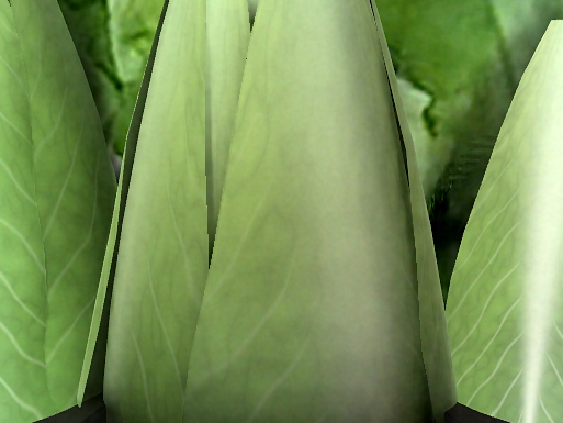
The picture puts the spot at pixel (277, 237) at a depth of 11.4 centimetres.
In this image, the depth of the spot at pixel (119, 319) is roughly 13.1 centimetres.
The estimated depth of the spot at pixel (137, 364) from the camera is 12.7 centimetres.
Measured in 3D, the distance from the spot at pixel (119, 319) to the spot at pixel (450, 75) is 14.2 centimetres.
